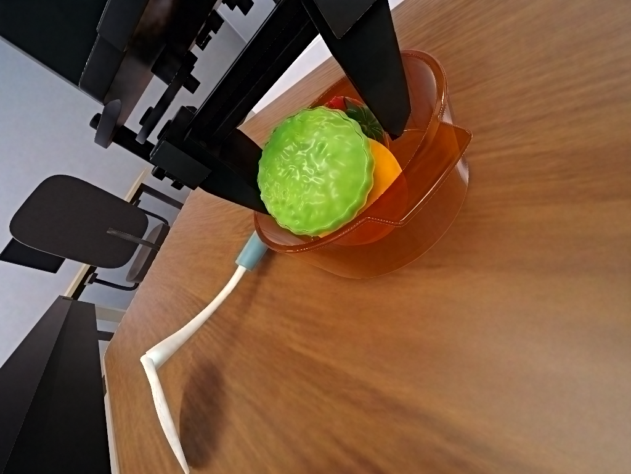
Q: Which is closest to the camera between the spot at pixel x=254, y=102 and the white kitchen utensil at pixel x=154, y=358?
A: the spot at pixel x=254, y=102
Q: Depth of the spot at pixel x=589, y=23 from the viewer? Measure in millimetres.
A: 82 millimetres
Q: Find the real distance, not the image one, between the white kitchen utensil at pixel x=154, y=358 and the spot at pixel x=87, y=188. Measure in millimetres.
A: 1925 millimetres
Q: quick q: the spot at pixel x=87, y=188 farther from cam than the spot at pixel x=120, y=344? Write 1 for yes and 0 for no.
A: 1
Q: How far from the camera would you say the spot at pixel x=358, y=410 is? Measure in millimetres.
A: 78 millimetres
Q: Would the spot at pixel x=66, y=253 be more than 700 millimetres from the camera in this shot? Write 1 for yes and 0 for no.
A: 1
